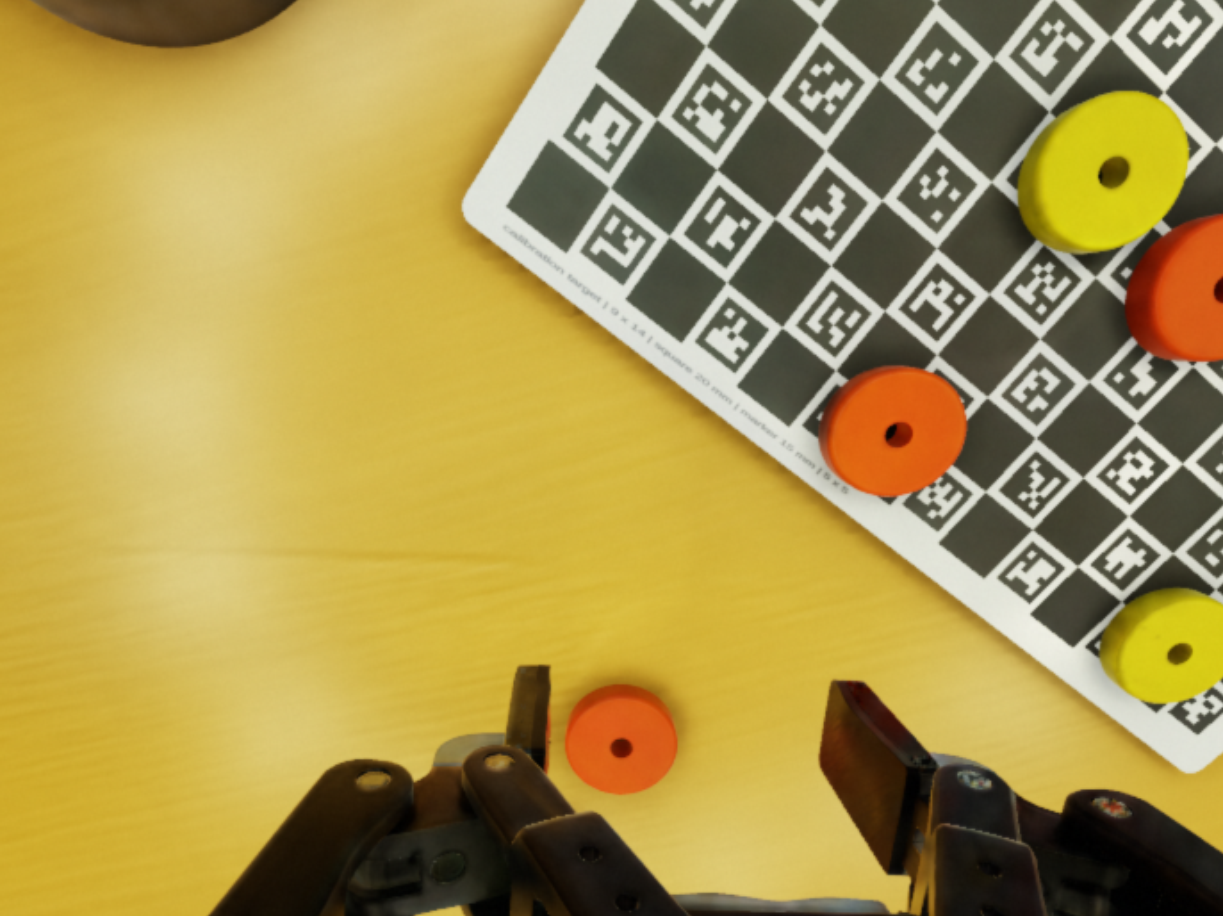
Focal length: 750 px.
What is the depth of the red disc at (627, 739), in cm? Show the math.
Actual size ≈ 3.6 cm
Opposite edges: (565, 739), (677, 739)
Size in the image = 677 - 565 = 112 px
Depth = focal length * actual size / size in the image = 750 * 3.6 / 112 = 24.1 cm
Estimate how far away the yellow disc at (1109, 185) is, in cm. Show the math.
Actual size ≈ 3.6 cm
Opposite edges: (1071, 108), (1135, 238)
Size in the image = sqrt((1135 - 1071)^2 + (238 - 108)^2) = 145 px
Depth = focal length * actual size / size in the image = 750 * 3.6 / 145 = 18.6 cm
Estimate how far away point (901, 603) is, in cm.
24.3
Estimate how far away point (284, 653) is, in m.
0.244
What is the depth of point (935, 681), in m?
0.251
